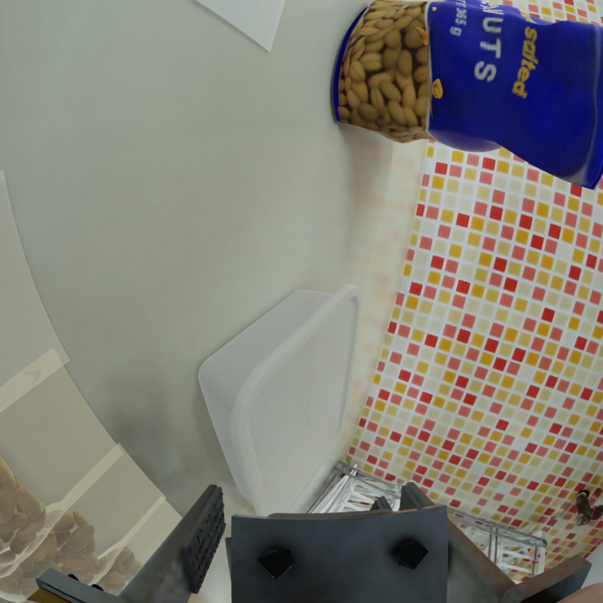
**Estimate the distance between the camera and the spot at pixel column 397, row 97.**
Approx. 15.5 centimetres

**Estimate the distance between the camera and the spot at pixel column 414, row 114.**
Approx. 15.7 centimetres

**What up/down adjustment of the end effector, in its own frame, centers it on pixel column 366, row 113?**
Up by 21.9 centimetres

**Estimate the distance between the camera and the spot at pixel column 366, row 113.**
Approx. 16.9 centimetres

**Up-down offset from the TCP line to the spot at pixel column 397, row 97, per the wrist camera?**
Up by 22.3 centimetres

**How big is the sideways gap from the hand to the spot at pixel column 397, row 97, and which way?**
Right by 5.3 centimetres

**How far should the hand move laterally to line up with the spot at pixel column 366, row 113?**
Right by 3.6 centimetres

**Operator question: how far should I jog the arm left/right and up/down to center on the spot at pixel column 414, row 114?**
Right by 6.3 centimetres, up by 21.3 centimetres

